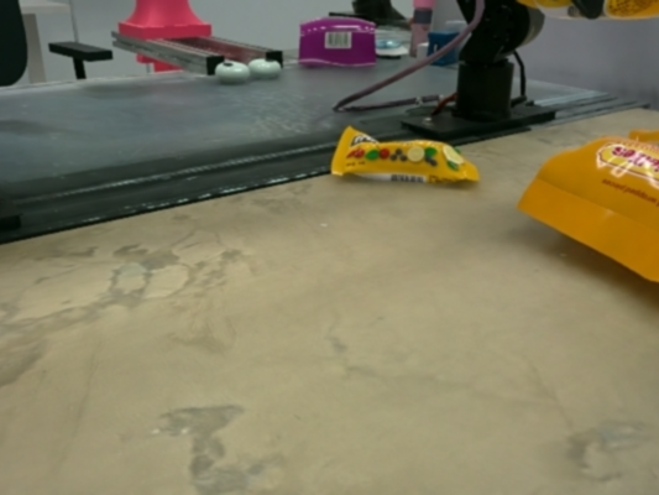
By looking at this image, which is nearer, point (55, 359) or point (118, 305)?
point (55, 359)

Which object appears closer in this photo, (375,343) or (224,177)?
(375,343)

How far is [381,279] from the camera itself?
0.403m

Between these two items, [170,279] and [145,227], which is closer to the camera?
[170,279]

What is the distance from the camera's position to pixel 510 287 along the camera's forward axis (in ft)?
1.292

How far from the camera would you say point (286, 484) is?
0.808 feet

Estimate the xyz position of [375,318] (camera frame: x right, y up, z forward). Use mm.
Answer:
(25, -38, 359)

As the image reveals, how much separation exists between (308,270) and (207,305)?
0.235 feet

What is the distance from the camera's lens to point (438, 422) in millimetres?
279

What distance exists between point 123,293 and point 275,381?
12.7 cm

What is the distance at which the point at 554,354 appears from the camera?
32.8cm

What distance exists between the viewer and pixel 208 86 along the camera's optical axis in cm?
97.0

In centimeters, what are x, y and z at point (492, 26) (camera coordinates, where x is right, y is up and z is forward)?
(17.0, 22.9, 68.8)

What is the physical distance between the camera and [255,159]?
62.5 centimetres

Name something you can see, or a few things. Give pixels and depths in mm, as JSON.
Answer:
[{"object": "yellow candy bag", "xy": [425, 170], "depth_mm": 571}, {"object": "pale mint ovoid", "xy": [236, 69], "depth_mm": 979}, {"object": "purple candy bag", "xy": [351, 38], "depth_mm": 1127}]

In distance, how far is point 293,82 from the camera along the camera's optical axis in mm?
1005

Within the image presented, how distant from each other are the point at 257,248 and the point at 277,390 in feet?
0.526

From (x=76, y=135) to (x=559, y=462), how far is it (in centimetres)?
60.3
